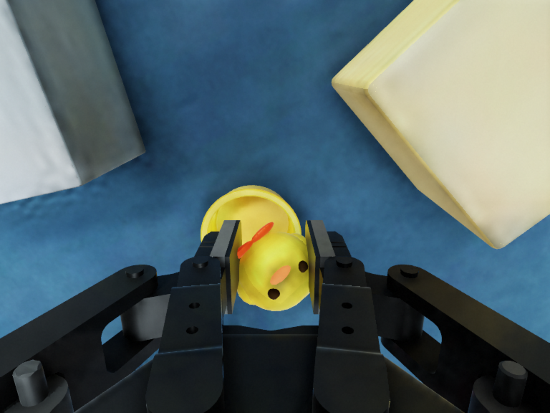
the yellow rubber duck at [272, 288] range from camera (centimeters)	14
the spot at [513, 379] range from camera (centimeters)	7
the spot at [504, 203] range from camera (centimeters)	12
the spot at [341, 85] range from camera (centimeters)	15
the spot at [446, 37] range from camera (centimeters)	10
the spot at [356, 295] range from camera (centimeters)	9
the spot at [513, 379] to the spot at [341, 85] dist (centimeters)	11
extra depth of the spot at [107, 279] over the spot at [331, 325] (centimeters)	3
